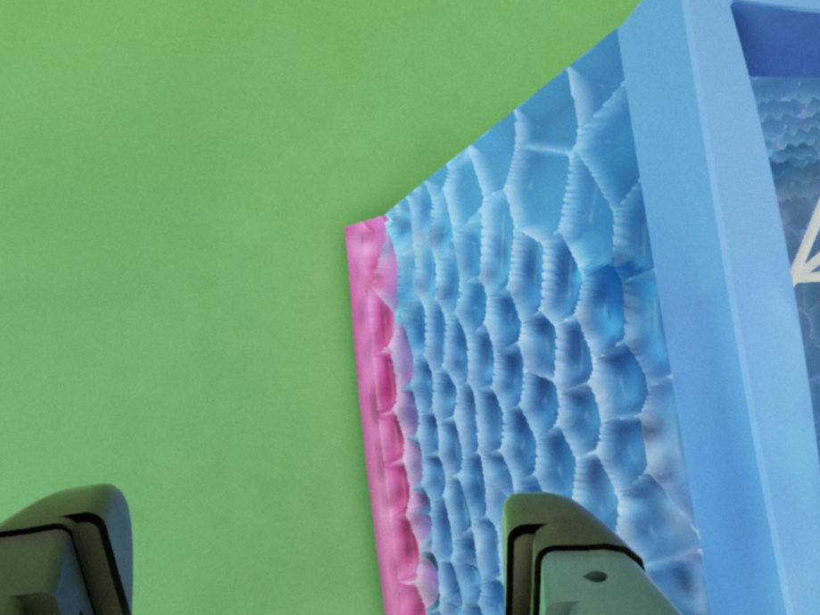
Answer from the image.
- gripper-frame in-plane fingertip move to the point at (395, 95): left by 0.6 cm / down by 1.2 cm
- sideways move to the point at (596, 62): right by 3.4 cm
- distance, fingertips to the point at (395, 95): 21.3 cm
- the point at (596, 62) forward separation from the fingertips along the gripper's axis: 8.4 cm
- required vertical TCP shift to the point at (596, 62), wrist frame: up by 2.3 cm
